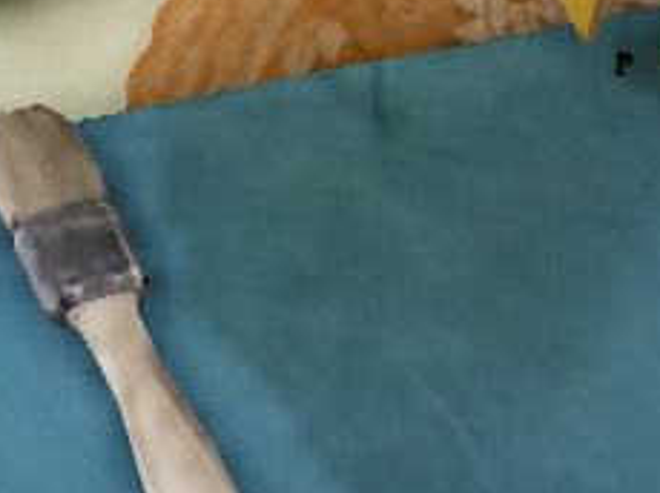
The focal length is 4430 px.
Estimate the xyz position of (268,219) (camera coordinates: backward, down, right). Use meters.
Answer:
(-1.044, -0.006, -0.015)

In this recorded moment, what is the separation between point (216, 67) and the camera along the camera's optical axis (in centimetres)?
108.2

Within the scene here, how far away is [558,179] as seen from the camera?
105.5cm

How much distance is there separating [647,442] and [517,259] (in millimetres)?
61

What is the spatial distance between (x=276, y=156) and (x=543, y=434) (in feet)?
0.339

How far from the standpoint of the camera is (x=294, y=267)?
40.72 inches

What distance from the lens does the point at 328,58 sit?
42.74 inches

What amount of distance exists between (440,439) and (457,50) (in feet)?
0.402

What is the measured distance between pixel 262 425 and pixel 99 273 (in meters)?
0.054

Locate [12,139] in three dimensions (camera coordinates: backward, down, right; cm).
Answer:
(-104.6, -2.5, -7.5)

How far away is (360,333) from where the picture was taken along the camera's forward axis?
1.022m

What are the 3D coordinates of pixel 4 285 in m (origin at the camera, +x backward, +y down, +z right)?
(-1.029, 0.009, -0.076)

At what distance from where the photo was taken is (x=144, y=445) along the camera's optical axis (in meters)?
0.989

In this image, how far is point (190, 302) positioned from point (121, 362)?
3.0cm

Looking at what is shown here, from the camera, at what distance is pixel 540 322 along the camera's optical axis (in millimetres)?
1026

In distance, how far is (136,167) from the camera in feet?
3.460

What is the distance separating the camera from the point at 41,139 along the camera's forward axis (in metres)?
1.046

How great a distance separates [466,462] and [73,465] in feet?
0.290
